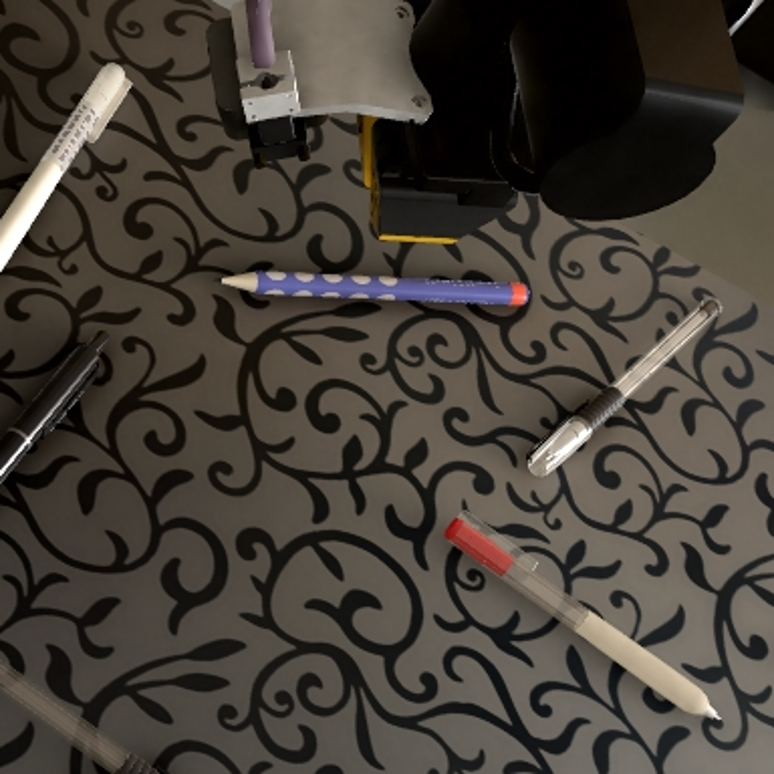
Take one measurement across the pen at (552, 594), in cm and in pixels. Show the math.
Actual span ≈ 13.9 cm
Opposite edges: (451, 521), (715, 711)
Span in the image = √((715 - 451)² + (711 - 521)²) = 325 px
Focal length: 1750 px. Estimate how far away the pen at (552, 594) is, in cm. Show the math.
Depth = focal length × actual span / span in the image = 1750 × 13.9 / 325 = 74.8 cm
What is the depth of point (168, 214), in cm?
77.7
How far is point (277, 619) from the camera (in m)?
0.705
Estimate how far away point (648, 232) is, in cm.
147.5
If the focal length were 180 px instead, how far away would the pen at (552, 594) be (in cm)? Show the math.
Depth = focal length × actual span / span in the image = 180 × 13.9 / 325 = 7.7 cm
